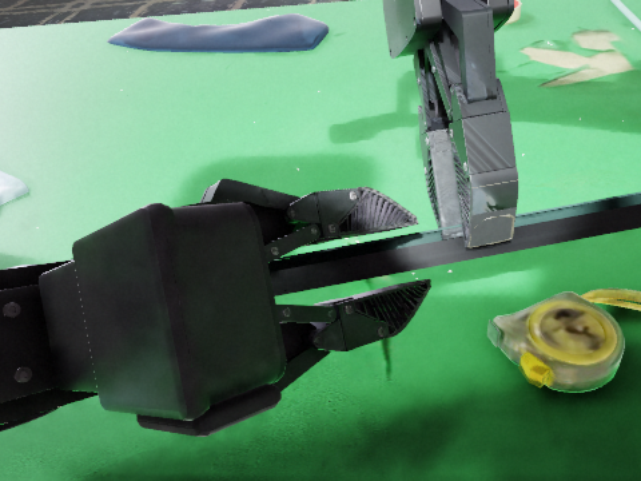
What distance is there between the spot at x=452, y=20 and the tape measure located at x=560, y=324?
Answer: They're about 19.5 centimetres apart.
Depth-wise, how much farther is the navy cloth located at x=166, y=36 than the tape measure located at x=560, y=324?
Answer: I'd say 59.8 centimetres.
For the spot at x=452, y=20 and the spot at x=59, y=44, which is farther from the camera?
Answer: The spot at x=59, y=44 is farther.
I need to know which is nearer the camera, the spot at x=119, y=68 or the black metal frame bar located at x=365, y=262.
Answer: The nearer one is the black metal frame bar located at x=365, y=262.
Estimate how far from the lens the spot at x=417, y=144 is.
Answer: Maybe 57.7 centimetres.
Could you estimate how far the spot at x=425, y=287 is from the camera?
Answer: Maybe 30.6 centimetres.
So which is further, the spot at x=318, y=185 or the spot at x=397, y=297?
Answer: The more distant is the spot at x=318, y=185.
